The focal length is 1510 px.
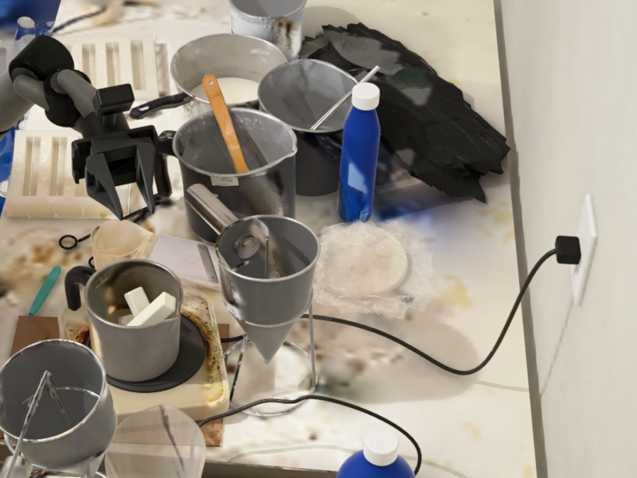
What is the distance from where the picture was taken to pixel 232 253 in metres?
1.924

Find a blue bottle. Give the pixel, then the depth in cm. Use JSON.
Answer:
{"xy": [356, 184], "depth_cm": 220.2}

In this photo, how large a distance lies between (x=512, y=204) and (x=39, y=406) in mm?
954

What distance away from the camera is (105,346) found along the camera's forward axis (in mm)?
1906

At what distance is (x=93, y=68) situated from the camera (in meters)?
2.494

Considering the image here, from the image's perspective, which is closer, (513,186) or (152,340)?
(152,340)

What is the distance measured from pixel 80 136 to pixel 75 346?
693 millimetres

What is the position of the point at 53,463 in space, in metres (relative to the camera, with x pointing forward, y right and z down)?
(1.683, -0.295, 0.250)

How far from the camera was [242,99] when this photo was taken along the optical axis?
2.451 m

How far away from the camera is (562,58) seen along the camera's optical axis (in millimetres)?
2047

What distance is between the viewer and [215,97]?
7.242 feet

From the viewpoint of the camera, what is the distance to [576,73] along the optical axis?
193.3cm

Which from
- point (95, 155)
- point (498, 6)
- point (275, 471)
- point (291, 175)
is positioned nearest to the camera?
point (95, 155)

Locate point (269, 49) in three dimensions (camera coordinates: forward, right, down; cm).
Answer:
(244.2, -7.9, -30.6)

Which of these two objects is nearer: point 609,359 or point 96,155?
point 609,359

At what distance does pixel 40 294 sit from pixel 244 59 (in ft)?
1.918

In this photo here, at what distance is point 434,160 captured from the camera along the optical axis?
2349 millimetres

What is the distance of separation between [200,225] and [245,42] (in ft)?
1.354
